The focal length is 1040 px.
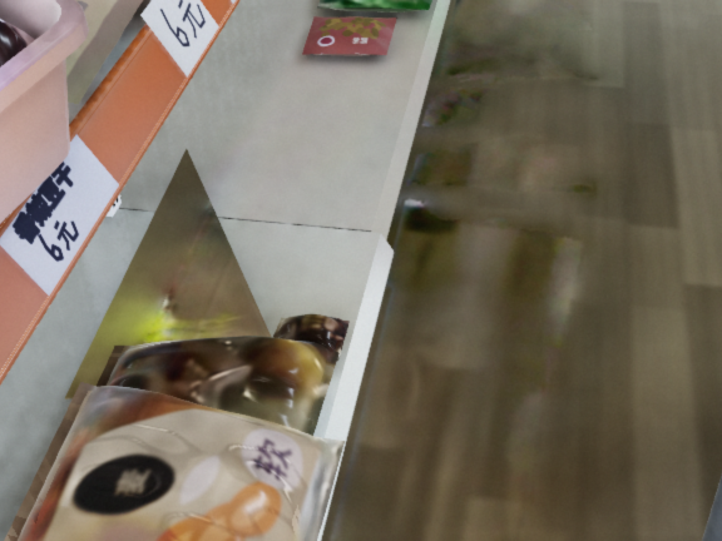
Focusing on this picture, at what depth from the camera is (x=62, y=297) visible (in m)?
1.202

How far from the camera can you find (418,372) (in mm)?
1247

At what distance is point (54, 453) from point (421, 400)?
0.444 metres

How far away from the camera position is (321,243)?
4.160 ft

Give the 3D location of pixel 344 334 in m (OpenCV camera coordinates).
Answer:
(-0.018, 0.069, 1.106)

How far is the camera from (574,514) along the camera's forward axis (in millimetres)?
1081

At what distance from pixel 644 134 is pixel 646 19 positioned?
415 mm

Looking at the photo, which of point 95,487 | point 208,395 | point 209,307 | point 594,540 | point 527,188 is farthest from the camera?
point 527,188

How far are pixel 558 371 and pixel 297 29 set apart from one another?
780mm

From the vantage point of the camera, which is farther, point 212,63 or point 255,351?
point 212,63

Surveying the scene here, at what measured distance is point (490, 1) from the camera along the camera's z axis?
2.029 meters

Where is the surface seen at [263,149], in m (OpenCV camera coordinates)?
(-0.134, -0.167, 1.434)

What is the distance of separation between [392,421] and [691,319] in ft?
1.360

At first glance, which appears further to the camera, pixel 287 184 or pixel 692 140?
pixel 692 140

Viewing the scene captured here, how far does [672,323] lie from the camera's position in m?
1.302

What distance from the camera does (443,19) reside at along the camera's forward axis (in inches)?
70.13

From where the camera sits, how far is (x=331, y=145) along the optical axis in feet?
4.716
